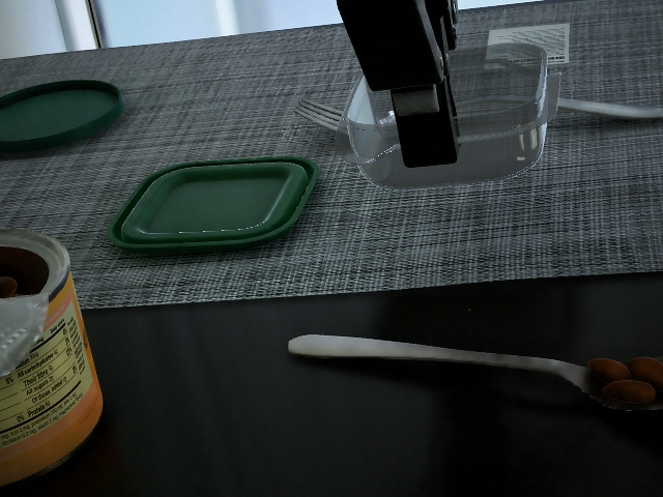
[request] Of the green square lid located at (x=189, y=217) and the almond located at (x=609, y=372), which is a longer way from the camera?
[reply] the green square lid
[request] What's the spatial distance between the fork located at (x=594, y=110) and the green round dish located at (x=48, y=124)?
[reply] 301 mm
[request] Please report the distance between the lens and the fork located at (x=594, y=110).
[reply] 714 mm
